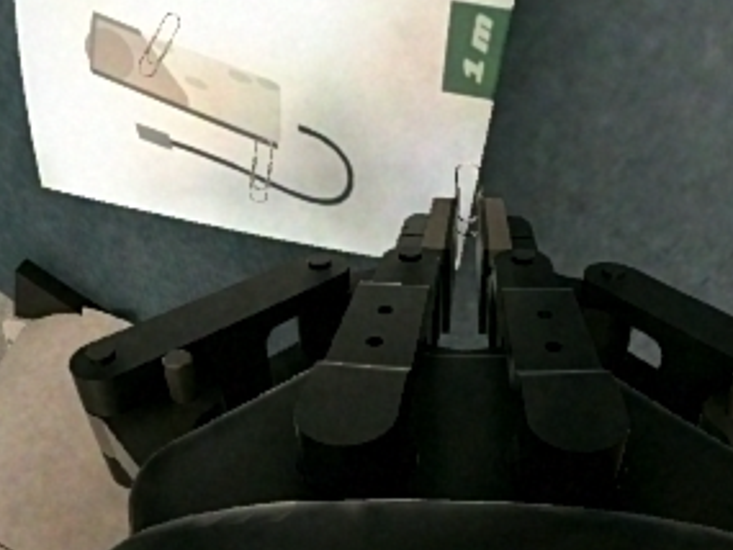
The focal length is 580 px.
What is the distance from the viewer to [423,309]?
90 mm

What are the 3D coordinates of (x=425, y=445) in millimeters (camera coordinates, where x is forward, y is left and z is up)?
(71, -7, -22)

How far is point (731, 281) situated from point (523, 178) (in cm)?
11.6

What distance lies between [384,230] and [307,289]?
107 mm

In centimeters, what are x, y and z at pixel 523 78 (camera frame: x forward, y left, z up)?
(19.0, -5.5, 7.0)

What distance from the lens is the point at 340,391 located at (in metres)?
0.07

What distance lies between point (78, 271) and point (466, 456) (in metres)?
0.29

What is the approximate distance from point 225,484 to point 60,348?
0.893 feet

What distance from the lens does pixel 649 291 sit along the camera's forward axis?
0.325 ft

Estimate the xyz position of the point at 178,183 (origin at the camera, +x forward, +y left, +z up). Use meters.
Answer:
(0.217, 0.074, 0.033)

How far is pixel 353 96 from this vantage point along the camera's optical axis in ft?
0.59

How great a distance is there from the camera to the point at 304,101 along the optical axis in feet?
0.61

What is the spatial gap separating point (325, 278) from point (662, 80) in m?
0.15

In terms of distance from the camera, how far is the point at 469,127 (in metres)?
0.18

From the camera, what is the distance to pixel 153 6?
0.568 feet

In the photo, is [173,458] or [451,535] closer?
[451,535]

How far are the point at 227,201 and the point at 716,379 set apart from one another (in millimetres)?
181

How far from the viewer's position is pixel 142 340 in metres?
0.09

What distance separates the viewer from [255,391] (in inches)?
4.16
